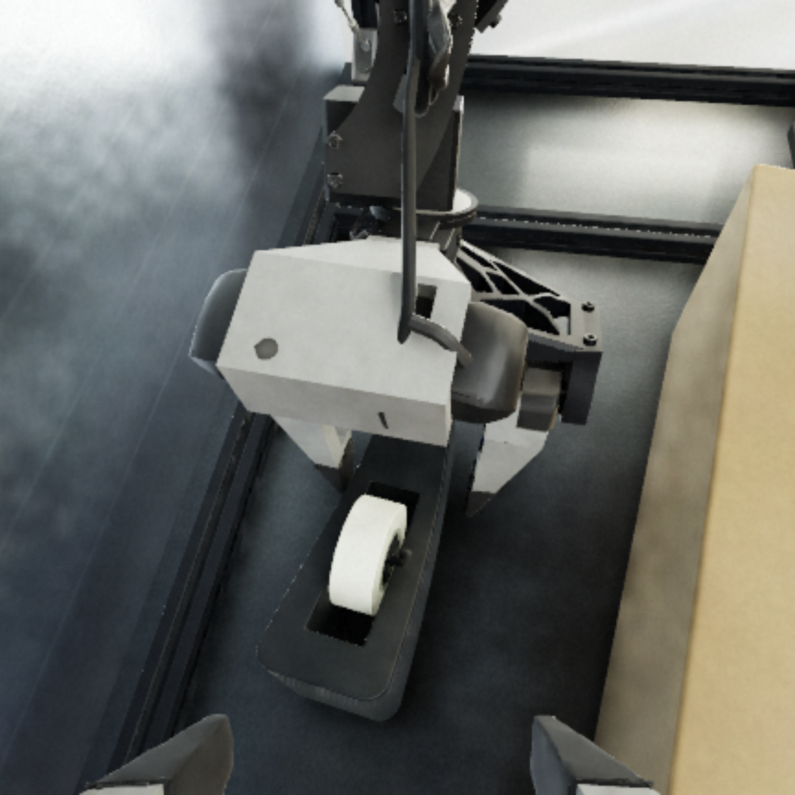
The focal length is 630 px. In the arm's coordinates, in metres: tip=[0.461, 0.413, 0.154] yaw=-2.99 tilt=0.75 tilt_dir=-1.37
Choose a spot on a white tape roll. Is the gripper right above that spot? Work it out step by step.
White tape roll: pixel (376, 551)
Spot straight below the gripper: (425, 749)
Offset right in the image: about -0.018 m
Offset up in the image: about 0.070 m
Image right, in the arm's axes = (cos(yaw), sin(yaw)) = (cos(-2.99), sin(-2.99)) = (-0.989, -0.151)
Image up, in the arm's axes = (-sin(yaw), cos(yaw)) = (0.151, -0.989)
Move = offset right * image right + offset up * image up = -0.018 * (-0.989, -0.151) + 0.070 * (0.151, -0.989) = (0.028, -0.067) m
New position = tip + move = (0.461, 0.413) + (0.028, -0.067) = (0.489, 0.346) m
Distance to move = sqrt(0.028^2 + (-0.067)^2) = 0.073 m
Lined up (within 0.02 m)? 0.073 >= 0.02, so no
